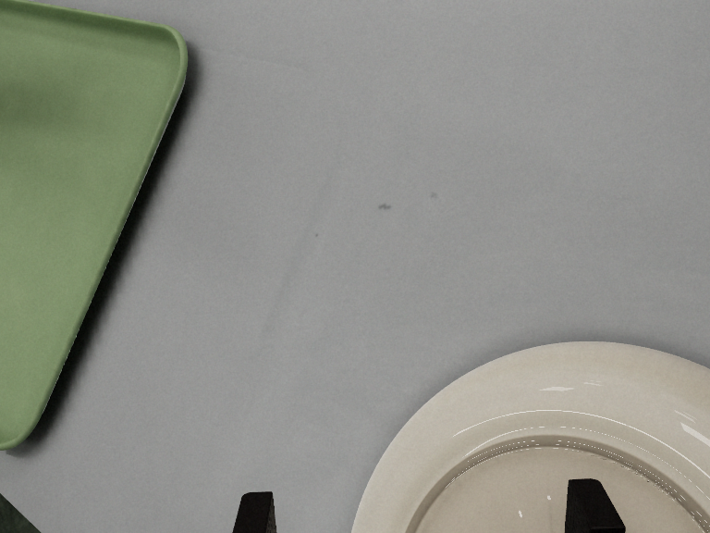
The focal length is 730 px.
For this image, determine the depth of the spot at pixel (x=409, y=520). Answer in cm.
about 24.8 cm
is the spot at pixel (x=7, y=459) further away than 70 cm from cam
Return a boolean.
false
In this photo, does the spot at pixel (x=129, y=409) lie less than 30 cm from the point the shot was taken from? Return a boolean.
false
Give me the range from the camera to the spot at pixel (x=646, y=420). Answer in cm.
about 22.1 cm
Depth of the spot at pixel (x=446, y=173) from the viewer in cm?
about 31.3 cm
